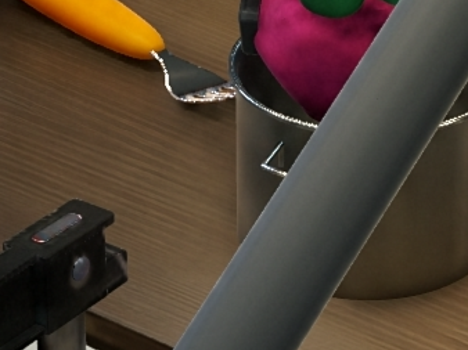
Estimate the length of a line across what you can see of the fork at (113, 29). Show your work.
Actual span ≈ 1.7 cm
Edge pixels: (104, 45), (127, 8)
Apparent span = sqrt((127 - 104)^2 + (45 - 8)^2) = 44 px
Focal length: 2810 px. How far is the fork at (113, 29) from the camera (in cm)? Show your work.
Depth = focal length * actual span / apparent span = 2810 * 1.7 / 44 = 108.6 cm
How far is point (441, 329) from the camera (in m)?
0.921
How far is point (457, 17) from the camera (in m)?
0.406
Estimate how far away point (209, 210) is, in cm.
98.1
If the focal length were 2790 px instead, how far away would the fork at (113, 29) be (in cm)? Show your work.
Depth = focal length * actual span / apparent span = 2790 * 1.7 / 44 = 107.8 cm
